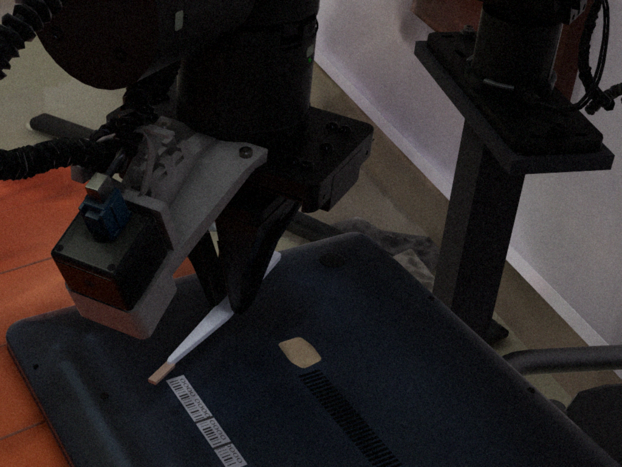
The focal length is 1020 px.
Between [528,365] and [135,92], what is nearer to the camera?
[135,92]

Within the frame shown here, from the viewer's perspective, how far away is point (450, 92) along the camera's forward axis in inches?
32.21

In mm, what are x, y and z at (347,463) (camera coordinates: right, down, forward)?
(16, 99, 440)

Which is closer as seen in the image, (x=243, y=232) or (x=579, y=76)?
(x=243, y=232)

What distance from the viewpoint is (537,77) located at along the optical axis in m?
0.774

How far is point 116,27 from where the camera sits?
12.84 inches

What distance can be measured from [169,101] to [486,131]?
1.173ft

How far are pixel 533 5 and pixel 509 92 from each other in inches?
2.82

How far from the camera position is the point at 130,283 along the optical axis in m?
0.368

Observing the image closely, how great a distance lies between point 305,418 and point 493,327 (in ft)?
2.743

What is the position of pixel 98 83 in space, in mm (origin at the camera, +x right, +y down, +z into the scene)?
(-71, -50, 341)

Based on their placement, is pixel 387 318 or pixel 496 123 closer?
pixel 387 318

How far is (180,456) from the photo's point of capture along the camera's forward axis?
435mm

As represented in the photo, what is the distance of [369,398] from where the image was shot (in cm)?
47.6

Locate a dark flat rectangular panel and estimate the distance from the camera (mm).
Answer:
(68, 461), 448 mm

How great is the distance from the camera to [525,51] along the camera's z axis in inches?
29.86

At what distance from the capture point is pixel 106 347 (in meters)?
0.490

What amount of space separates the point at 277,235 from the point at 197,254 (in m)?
0.041
